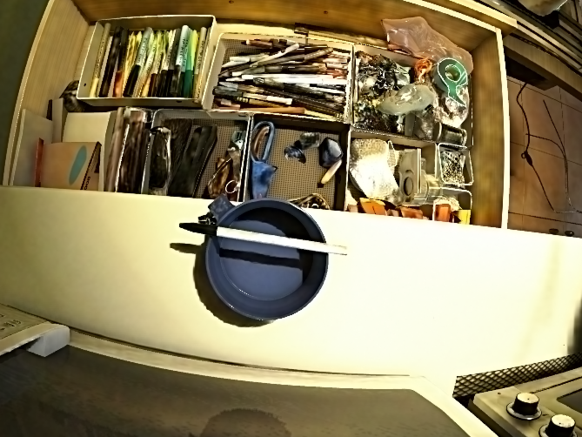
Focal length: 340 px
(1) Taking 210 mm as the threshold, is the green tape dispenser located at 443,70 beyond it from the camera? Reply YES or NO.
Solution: YES
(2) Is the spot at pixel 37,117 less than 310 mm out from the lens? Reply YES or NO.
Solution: NO
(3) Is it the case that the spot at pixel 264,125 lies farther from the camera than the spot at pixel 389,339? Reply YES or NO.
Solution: YES
